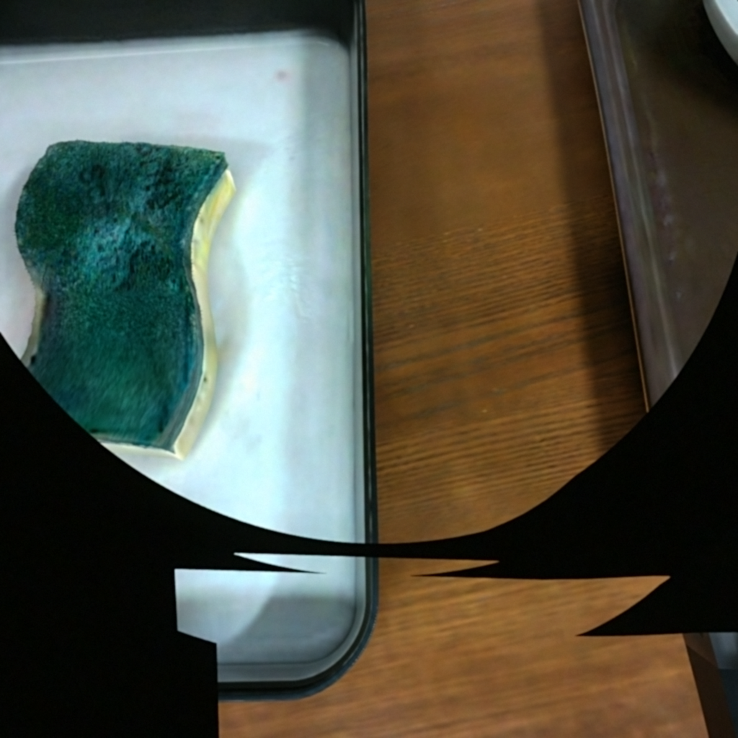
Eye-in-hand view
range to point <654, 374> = 237 mm
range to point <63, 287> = 243 mm
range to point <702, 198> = 279 mm
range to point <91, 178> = 259 mm
